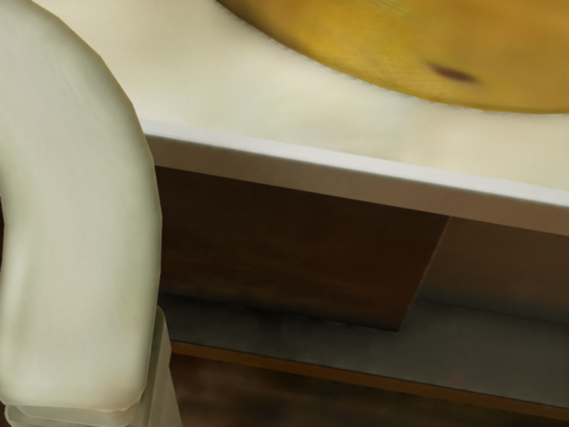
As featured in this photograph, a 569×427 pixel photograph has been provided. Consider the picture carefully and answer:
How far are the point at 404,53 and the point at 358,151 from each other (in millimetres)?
51

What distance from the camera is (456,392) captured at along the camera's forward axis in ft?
4.562

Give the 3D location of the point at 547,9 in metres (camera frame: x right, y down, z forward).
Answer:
(0.082, -0.064, 0.698)

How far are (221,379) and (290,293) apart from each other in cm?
28.2

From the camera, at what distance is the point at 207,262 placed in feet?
4.152

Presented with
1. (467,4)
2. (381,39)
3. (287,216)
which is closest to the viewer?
(467,4)

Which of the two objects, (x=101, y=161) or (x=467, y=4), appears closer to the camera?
(x=101, y=161)

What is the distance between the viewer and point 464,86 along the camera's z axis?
77.3cm

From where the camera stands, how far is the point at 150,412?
2.194ft

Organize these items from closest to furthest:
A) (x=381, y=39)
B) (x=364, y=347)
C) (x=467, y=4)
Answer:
(x=467, y=4)
(x=381, y=39)
(x=364, y=347)

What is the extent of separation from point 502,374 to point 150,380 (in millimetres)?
738

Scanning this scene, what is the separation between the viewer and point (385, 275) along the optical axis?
47.84 inches

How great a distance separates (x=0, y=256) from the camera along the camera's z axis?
4.466 ft

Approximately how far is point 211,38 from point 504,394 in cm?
62.7

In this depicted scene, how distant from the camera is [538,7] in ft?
2.287

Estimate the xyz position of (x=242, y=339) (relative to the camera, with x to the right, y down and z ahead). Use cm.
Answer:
(-2.6, 7.8, 138.5)

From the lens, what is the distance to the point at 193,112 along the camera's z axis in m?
0.794

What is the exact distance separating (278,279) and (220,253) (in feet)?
0.195

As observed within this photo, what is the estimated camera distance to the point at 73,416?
0.645 m

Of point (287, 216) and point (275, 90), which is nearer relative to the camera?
point (275, 90)

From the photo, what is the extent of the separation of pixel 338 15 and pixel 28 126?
16.5 centimetres

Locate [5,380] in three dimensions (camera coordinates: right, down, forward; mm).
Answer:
(-77, 46, 616)

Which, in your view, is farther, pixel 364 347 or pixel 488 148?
pixel 364 347
